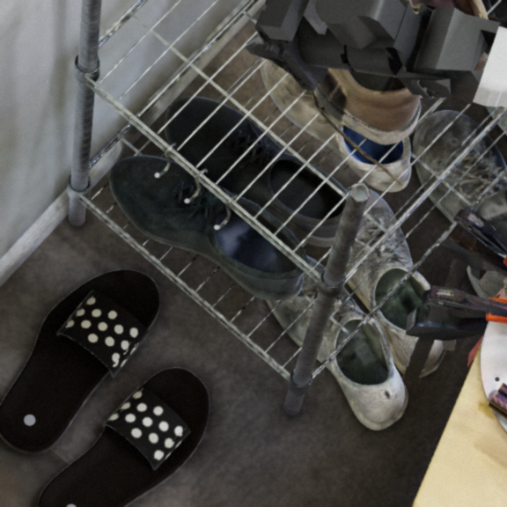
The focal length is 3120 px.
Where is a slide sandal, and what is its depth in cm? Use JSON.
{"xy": [58, 390], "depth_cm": 405.3}
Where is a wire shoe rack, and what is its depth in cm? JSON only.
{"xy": [91, 42], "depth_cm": 350.7}
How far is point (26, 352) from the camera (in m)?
4.083
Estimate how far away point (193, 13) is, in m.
4.023
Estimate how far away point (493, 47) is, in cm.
293.1
